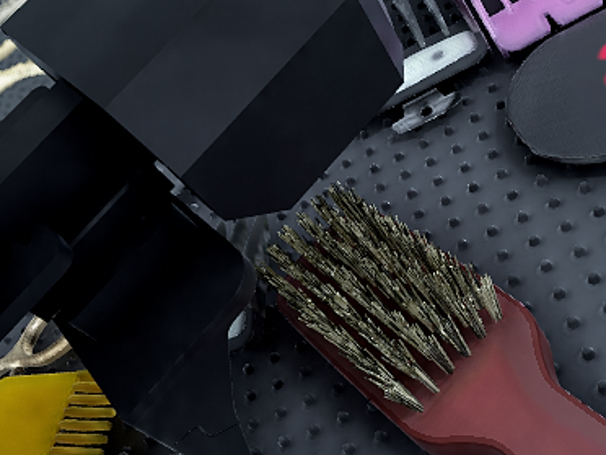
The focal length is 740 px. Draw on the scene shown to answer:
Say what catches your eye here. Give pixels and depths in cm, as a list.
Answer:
- pink clipper guard (502, 28): 21.4 cm
- yellow clipper guard (21, 450): 20.3 cm
- reddish-brown bristle brush (471, 361): 15.3 cm
- black clipper guard (432, 57): 22.1 cm

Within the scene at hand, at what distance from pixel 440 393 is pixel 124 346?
0.069 metres

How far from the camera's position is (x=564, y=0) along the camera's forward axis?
207mm

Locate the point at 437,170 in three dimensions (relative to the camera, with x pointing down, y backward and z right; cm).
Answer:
(-1.6, -20.7, 3.8)

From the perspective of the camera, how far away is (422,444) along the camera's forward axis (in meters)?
0.151

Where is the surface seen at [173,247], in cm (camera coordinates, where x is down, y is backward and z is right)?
(0.3, -11.7, -2.0)

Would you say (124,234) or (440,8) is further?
(440,8)

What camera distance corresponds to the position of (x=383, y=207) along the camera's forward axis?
208 mm

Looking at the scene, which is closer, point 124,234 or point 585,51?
point 124,234

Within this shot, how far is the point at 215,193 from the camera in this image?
0.097 meters

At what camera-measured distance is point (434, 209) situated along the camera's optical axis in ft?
0.655

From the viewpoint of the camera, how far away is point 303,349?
7.67 inches

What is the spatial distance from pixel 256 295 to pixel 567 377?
0.278 feet

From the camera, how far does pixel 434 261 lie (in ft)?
0.531

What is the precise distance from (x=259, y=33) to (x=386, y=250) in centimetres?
8.2

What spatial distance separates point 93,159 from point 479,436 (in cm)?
8.8

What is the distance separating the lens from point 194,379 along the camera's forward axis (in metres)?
0.114

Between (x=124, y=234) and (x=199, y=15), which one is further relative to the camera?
(x=124, y=234)
